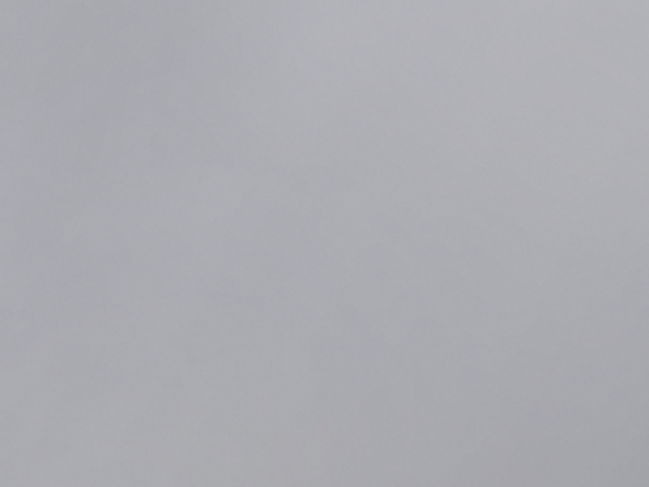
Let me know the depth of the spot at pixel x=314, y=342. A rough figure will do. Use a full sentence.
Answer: Seen from the camera, the spot at pixel x=314, y=342 lies at a depth of 78 centimetres.
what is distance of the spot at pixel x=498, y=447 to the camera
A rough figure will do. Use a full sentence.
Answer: The range from the camera to the spot at pixel x=498, y=447 is 76 centimetres.
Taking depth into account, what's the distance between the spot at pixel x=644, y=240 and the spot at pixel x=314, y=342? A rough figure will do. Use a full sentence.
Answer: The distance of the spot at pixel x=644, y=240 from the spot at pixel x=314, y=342 is about 13 centimetres.
